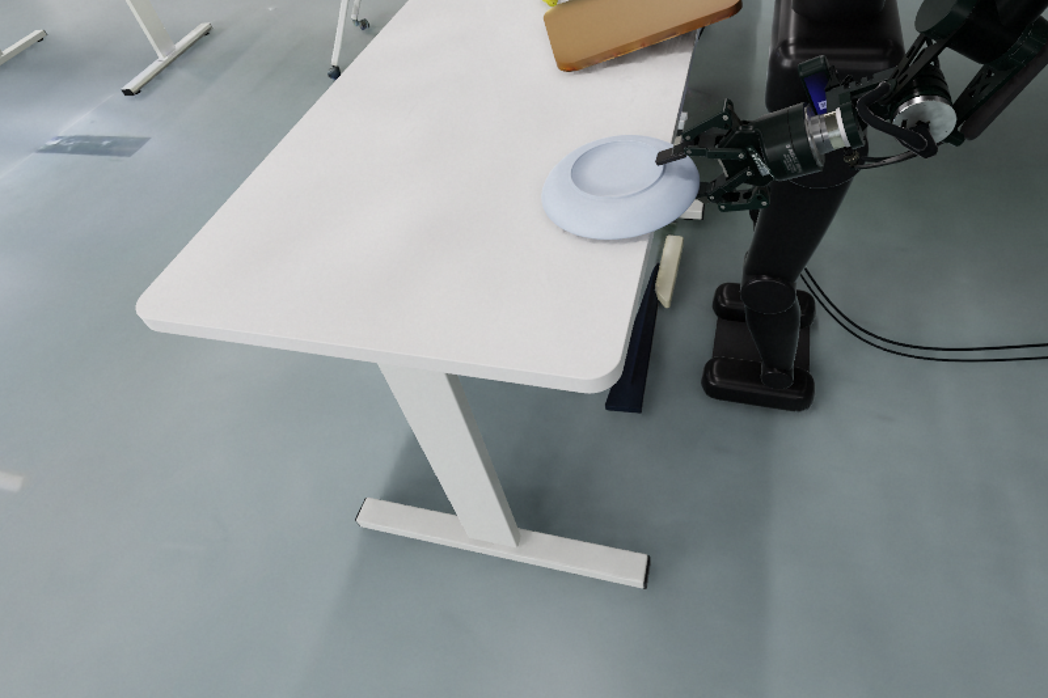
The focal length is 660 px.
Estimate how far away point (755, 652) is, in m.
1.105
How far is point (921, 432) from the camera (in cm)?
133.9
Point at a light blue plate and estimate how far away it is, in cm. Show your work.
Location: (583, 189)
Edges: (542, 187), (699, 187)
Apparent span = 699 - 542 = 157 px
Real span ≈ 19.2 cm
Distance from the camera = focal length * real span / apparent span = 660 * 19.2 / 157 = 80.7 cm
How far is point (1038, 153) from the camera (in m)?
1.883
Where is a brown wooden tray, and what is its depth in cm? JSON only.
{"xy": [620, 9], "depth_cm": 110.7}
